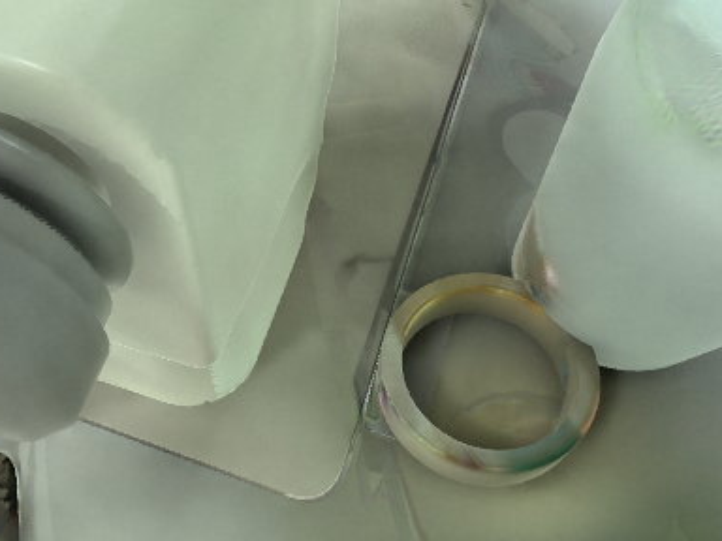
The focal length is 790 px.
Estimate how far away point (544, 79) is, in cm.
44.4
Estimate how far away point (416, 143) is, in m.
0.426
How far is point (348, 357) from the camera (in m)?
0.367
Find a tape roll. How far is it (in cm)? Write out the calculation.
Pixel: (422, 432)
Edge pixels: (402, 303), (561, 458)
Size in pixels = sqrt((561 - 402)^2 + (458 - 303)^2) = 222 px
Real size ≈ 9.0 cm
Distance = focal length * real size / size in pixels = 790 * 9.0 / 222 = 32.0 cm
